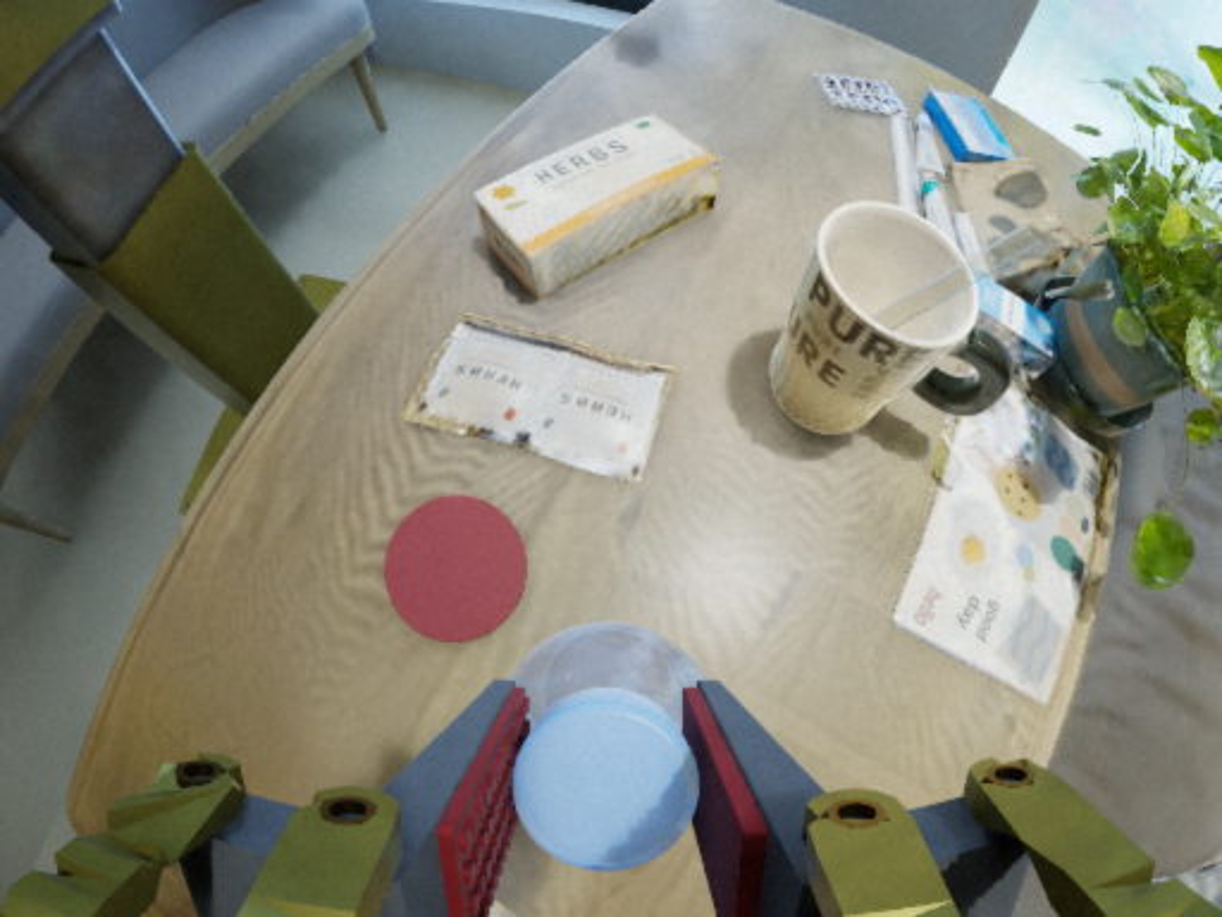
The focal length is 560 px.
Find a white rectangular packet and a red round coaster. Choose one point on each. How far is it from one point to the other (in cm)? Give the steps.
White rectangular packet: pixel (545, 404), depth ~ 34.9 cm
Red round coaster: pixel (430, 562), depth ~ 32.0 cm
Offset in the image plane ~ 11.6 cm
Depth offset = 34.9 - 32.0 = 2.9 cm
Distance = sqrt(offset in the image plane**2 + depth offset**2) = sqrt(11.6**2 + 2.9**2) = 12.0 cm
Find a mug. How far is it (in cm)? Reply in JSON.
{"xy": [829, 316], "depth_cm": 24.8}
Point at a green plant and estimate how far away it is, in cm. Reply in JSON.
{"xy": [1137, 335], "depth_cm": 24.8}
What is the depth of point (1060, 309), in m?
0.351
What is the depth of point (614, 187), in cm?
35.3
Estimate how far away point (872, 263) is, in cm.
29.6
